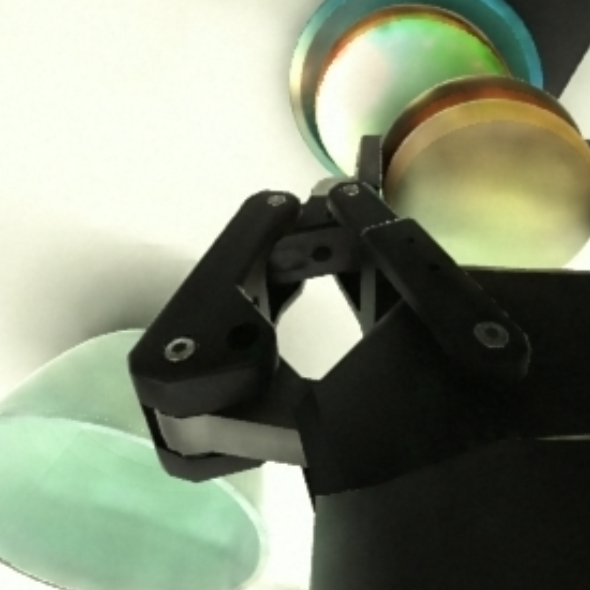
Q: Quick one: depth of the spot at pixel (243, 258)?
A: around 10.4 cm
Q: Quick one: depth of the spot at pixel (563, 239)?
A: around 13.4 cm
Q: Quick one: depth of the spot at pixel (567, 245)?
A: around 13.5 cm
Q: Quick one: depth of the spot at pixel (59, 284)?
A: around 29.9 cm
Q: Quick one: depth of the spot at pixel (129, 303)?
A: around 30.0 cm
